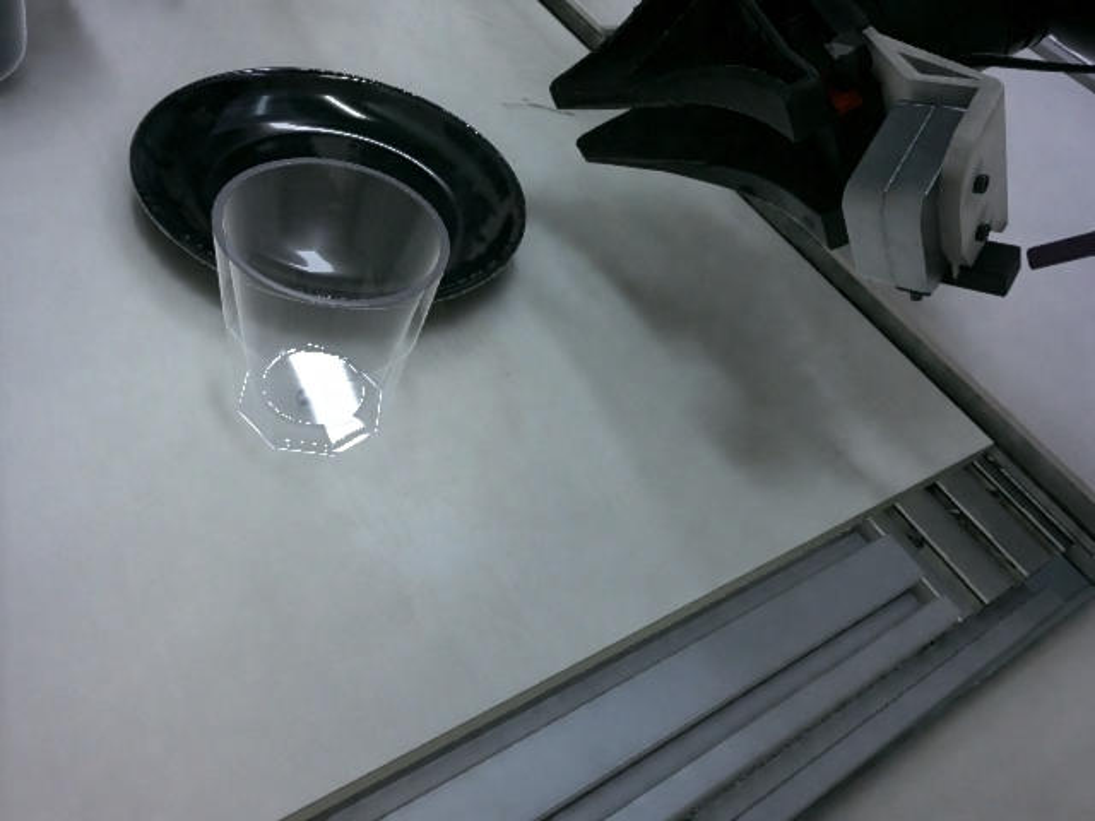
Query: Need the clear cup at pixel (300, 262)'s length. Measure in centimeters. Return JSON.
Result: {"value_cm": 8.8}
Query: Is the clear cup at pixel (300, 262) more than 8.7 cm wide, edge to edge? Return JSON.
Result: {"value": false}
